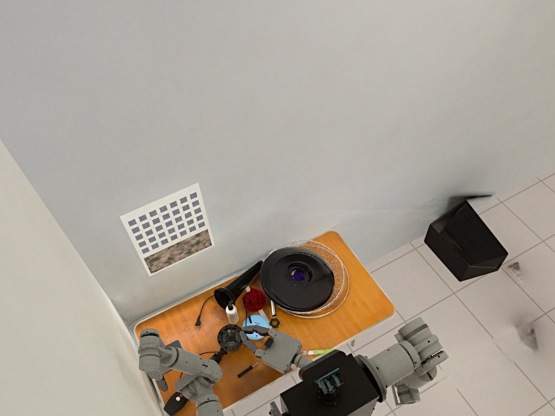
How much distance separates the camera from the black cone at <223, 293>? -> roughly 2.55 meters
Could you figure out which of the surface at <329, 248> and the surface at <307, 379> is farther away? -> the surface at <329, 248>
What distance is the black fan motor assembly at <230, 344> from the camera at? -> roughly 2.34 meters
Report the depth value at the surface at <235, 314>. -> roughly 2.41 meters
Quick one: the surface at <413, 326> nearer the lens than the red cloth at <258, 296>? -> yep
